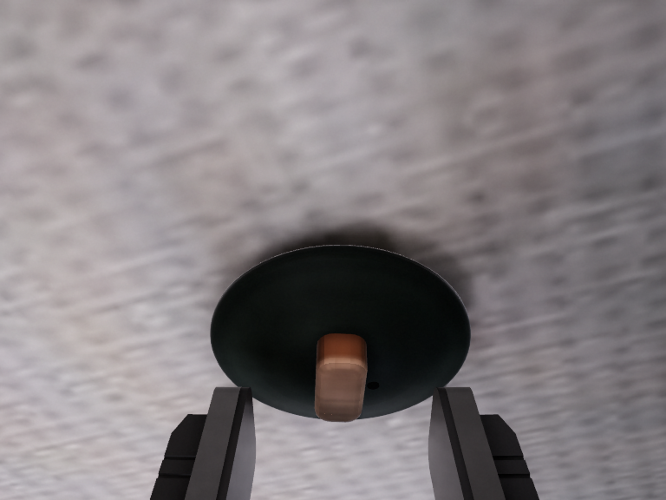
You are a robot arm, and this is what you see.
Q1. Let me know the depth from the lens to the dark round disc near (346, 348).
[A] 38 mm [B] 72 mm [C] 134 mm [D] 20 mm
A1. C

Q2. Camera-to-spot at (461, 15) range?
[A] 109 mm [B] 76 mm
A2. A

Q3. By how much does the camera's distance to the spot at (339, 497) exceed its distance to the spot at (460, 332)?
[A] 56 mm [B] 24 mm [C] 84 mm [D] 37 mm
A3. C

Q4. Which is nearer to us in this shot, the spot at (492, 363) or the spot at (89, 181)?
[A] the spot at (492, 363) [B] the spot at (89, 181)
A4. B

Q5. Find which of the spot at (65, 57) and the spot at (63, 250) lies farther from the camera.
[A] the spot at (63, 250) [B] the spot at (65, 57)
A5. A

